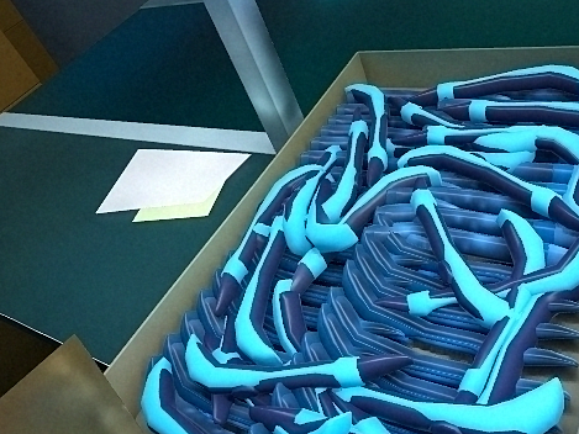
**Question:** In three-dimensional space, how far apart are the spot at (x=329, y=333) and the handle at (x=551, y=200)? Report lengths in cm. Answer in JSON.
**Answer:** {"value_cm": 21.5}

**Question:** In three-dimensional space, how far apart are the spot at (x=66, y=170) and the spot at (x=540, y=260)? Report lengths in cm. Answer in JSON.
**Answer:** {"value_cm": 74.5}

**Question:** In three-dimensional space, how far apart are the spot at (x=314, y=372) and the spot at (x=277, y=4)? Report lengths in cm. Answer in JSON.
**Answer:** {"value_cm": 89.3}

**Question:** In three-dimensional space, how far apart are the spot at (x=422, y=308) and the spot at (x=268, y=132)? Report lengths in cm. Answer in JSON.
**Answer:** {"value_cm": 32.6}

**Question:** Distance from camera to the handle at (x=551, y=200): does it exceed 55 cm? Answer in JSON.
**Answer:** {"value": false}

